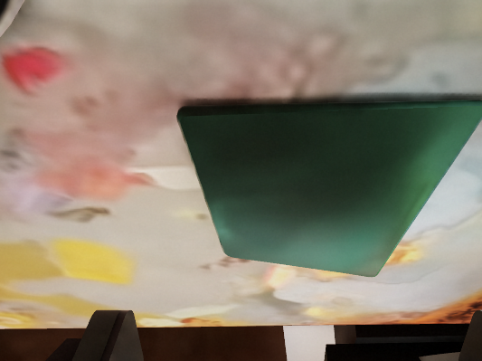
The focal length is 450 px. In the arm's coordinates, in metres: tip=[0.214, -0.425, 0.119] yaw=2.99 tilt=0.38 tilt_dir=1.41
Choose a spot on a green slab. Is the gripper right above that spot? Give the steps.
Green slab: at (285, 206)
Going straight down, the gripper lands at: (296, 196)
Offset right in the image ≈ -0.002 m
Offset up in the image ≈ -0.004 m
Image right, in the arm's axes = (cos(yaw), sin(yaw)) = (cos(2.99), sin(2.99)) = (-0.989, 0.151)
Image up, in the arm's axes = (-sin(yaw), cos(yaw)) = (-0.151, -0.989)
Move = offset right × image right + offset up × image up = -0.002 × (-0.989, 0.151) + (-0.004) × (-0.151, -0.989) = (0.003, 0.004) m
New position = tip + move = (0.214, -0.425) + (0.003, 0.004) = (0.217, -0.421) m
Distance to move = √(0.003² + 0.004²) = 0.005 m
Lined up (within 0.02 m)? 0.005 < 0.02, so yes
